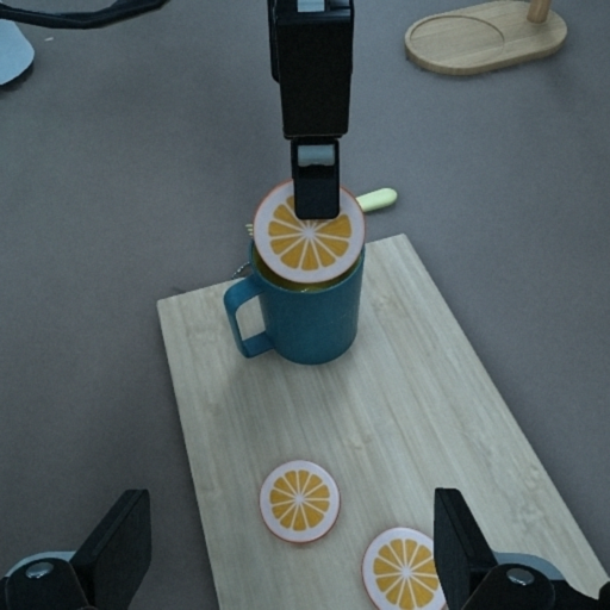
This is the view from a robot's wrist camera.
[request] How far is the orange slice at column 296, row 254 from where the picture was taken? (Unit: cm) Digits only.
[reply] 29.4
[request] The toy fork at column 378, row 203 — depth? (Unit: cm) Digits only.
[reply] 58.2
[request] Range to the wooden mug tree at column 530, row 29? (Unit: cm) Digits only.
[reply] 75.7
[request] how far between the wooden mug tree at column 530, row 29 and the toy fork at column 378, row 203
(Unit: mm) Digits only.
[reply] 383
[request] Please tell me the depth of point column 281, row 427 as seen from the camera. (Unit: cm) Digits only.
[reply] 43.0
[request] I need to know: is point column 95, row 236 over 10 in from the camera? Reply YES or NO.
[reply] YES.
